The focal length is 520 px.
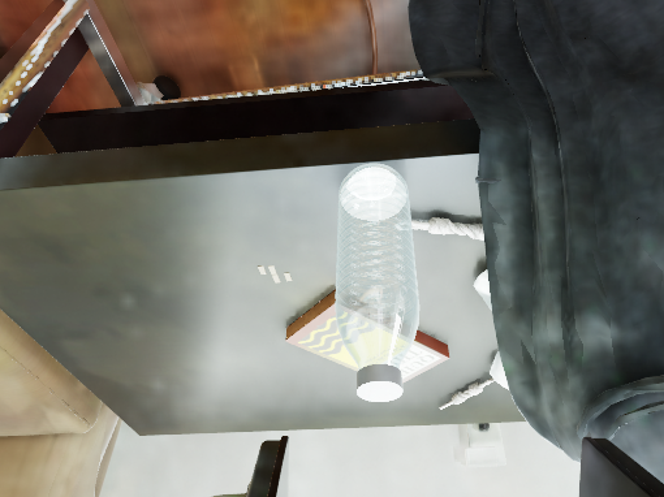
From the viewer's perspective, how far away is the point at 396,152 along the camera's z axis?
17.48 inches

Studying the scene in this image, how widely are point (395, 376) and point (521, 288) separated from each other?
0.121 m

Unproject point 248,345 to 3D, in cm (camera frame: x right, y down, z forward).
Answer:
(-10.8, 12.6, 67.1)

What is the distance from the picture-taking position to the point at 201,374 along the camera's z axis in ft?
2.401

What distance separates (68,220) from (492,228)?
0.394 metres

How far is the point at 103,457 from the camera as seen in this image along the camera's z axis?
1047 millimetres

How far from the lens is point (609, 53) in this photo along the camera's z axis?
39.9cm

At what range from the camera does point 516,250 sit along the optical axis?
1.258ft

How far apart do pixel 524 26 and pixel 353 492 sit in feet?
3.394

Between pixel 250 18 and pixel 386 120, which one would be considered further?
pixel 250 18

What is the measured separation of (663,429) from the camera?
258 millimetres

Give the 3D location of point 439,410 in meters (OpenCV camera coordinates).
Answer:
(0.171, 0.257, 0.804)

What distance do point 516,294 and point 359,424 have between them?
1.818 ft

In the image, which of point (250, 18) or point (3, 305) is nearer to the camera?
point (3, 305)

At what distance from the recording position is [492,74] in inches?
17.89

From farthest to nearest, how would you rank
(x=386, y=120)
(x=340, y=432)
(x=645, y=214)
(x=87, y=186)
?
(x=340, y=432) → (x=386, y=120) → (x=87, y=186) → (x=645, y=214)

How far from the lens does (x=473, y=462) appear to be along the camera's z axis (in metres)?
1.130
